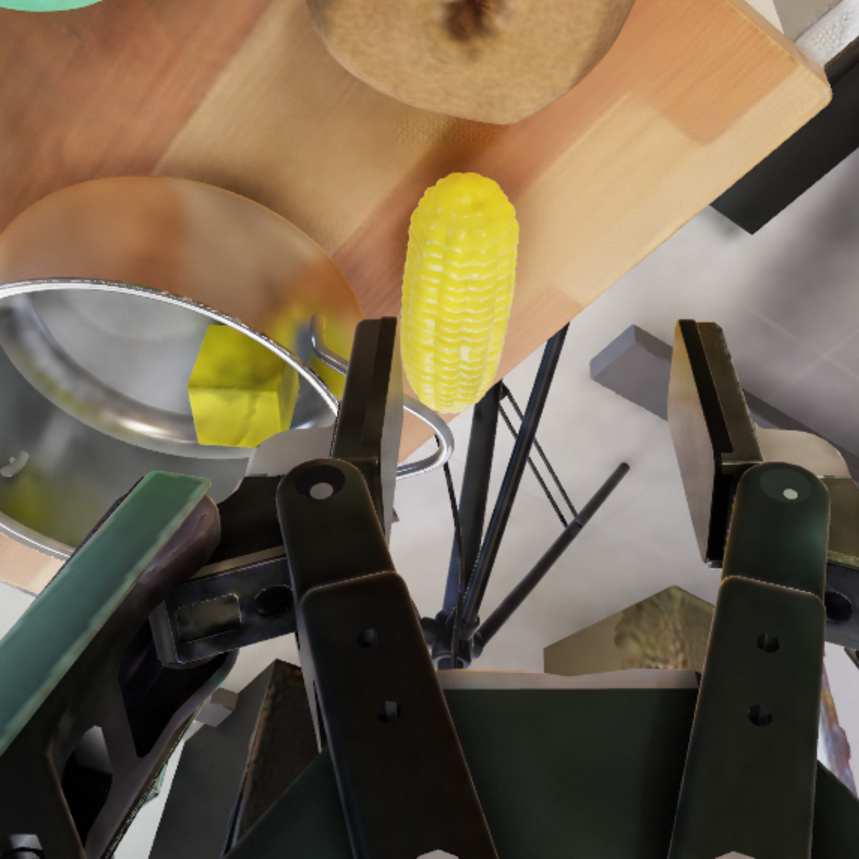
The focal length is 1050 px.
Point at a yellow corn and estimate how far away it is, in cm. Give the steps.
Position in the image: (457, 318)
Opposite edges: (402, 286), (511, 299)
Span in pixels = √((511 − 402)² + (299 − 286)²) = 110 px
Physical span ≈ 3.4 cm
Distance = focal length × physical span / span in pixels = 1050 × 3.4 / 110 = 32.5 cm
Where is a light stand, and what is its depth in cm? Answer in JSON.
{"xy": [451, 625], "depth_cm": 80.8}
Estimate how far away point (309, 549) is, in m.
0.127
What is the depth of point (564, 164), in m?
0.313
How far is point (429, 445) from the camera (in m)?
1.289
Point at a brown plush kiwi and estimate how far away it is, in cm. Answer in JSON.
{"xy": [432, 5], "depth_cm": 22.0}
